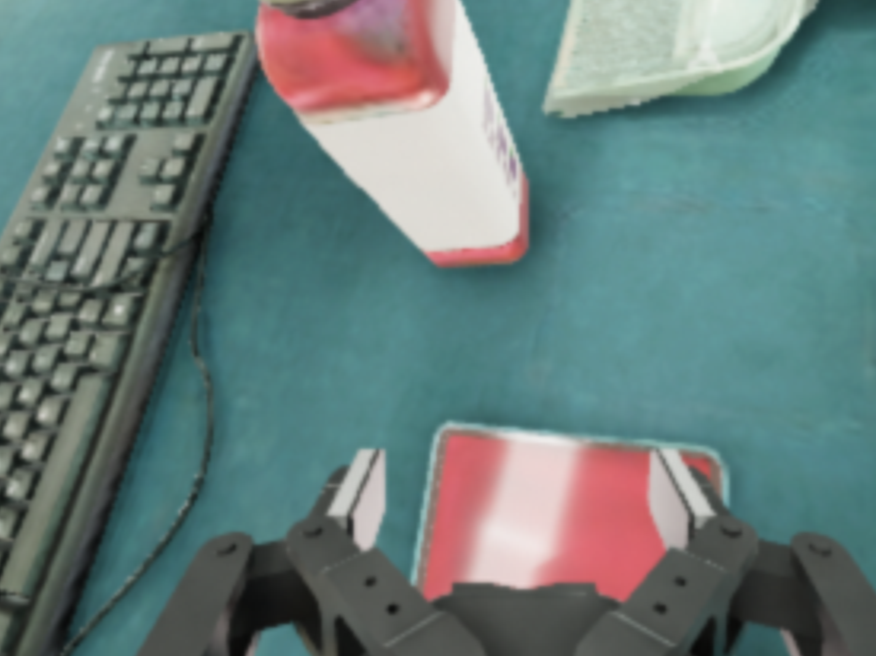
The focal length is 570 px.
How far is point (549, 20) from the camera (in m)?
0.36
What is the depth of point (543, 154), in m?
0.32
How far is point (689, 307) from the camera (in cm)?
27.2
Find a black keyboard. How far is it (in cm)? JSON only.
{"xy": [49, 460], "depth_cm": 30.2}
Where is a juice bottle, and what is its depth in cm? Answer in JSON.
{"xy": [393, 106], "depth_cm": 18.0}
